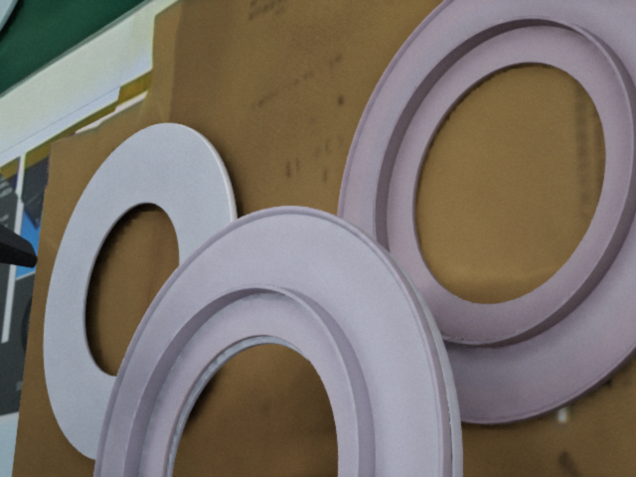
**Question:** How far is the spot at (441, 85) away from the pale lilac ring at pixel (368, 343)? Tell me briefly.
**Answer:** Best guess: 17.4 cm.

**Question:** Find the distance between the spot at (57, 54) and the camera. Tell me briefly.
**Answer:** Roughly 86.3 cm from the viewpoint.

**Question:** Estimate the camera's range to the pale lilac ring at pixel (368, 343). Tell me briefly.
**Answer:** 37.9 cm.

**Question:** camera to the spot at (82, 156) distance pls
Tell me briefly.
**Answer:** Looks like 77.1 cm.

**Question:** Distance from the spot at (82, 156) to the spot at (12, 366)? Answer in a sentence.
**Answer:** The distance is about 15.1 cm.

